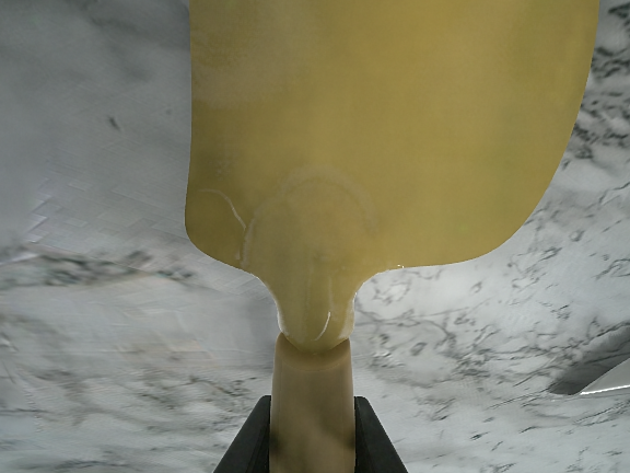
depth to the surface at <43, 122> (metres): 0.10
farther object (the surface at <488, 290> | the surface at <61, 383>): surface at <61, 383>
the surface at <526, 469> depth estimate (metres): 0.17
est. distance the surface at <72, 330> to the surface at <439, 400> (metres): 0.19
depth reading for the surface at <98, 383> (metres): 0.15
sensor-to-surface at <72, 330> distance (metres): 0.14
